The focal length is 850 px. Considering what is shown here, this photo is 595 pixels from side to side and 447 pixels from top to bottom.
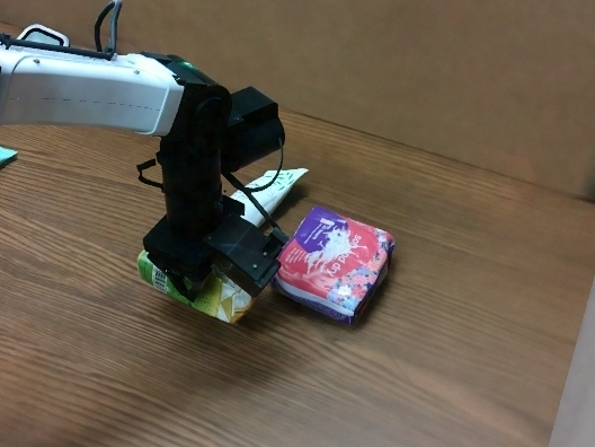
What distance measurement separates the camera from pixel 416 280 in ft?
3.441

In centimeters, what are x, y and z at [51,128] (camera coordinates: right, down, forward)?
(-36.4, -14.1, 125.7)

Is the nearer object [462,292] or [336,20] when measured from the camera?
[462,292]

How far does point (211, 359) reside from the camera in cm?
95.6

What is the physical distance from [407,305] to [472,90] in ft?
1.047

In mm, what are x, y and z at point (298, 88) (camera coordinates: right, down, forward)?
(1, -201, 1268)

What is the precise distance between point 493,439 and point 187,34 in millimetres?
753

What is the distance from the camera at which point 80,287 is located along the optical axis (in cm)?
103.1

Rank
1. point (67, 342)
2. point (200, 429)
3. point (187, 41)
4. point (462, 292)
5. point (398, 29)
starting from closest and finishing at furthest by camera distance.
point (200, 429) → point (67, 342) → point (462, 292) → point (398, 29) → point (187, 41)

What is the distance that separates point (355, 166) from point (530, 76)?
268 millimetres

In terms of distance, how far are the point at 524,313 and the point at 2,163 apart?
73.7 centimetres

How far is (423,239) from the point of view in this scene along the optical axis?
110.1cm

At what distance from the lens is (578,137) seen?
111.5 centimetres

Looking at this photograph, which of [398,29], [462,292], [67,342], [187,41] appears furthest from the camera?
[187,41]

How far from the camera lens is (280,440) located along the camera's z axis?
881mm

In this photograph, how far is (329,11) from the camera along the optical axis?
1.160m

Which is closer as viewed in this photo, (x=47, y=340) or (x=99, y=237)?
(x=47, y=340)

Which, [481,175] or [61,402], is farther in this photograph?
[481,175]

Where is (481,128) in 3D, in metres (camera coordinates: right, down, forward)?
(0.254, -0.131, 1.172)

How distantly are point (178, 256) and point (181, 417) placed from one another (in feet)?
0.590

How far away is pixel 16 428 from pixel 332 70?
25.45 inches

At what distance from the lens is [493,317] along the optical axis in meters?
1.007

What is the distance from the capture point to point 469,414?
0.908m
